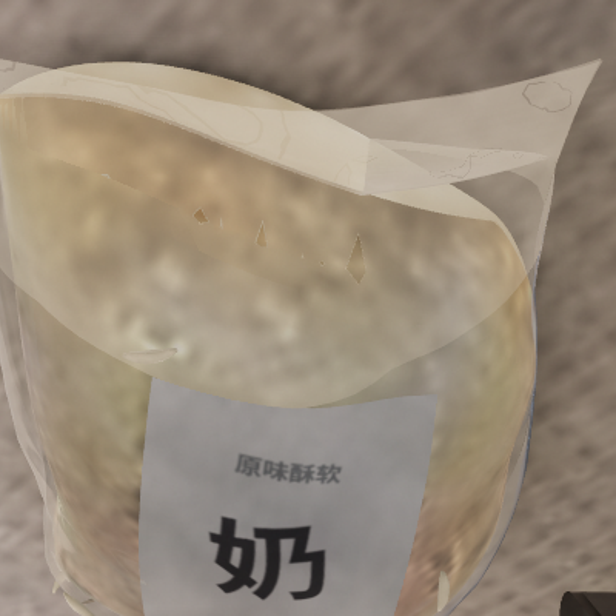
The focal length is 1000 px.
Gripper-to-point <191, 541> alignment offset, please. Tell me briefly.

1.1 centimetres to the left and 0.9 centimetres up.

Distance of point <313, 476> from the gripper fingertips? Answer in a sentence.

I'd put it at 2.4 centimetres.

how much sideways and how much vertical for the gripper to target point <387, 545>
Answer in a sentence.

Correction is 2.1 centimetres to the right and 0.7 centimetres up.

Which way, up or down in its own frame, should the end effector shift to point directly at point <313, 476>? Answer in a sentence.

In the gripper's own frame, pointing straight at point <313, 476> requires the gripper to move up.

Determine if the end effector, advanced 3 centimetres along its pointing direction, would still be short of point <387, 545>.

No.

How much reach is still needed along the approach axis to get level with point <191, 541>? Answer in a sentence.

Point <191, 541> is 1.4 centimetres ahead.

